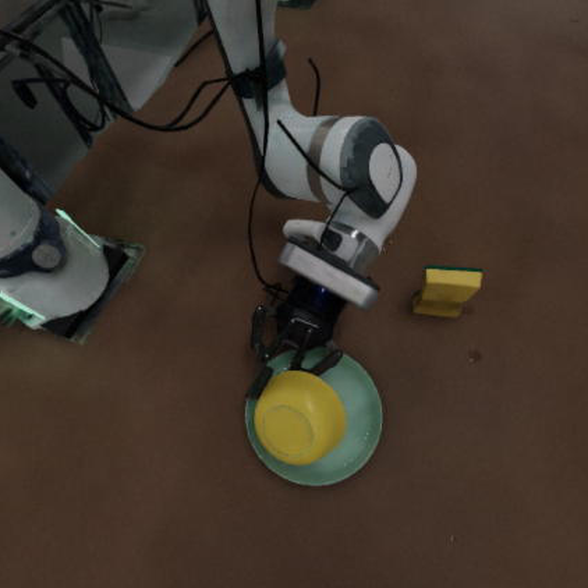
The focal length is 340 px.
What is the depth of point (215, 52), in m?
0.858
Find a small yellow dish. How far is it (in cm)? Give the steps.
Pixel: (291, 422)
Opposite edges: (266, 386), (331, 451)
Span in pixels = √((331 - 266)² + (451 - 386)²) = 92 px
Real span ≈ 10.9 cm
Depth = focal length · real span / span in pixels = 340 · 10.9 / 92 = 40.3 cm
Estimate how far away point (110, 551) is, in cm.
42.7
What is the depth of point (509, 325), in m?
0.515
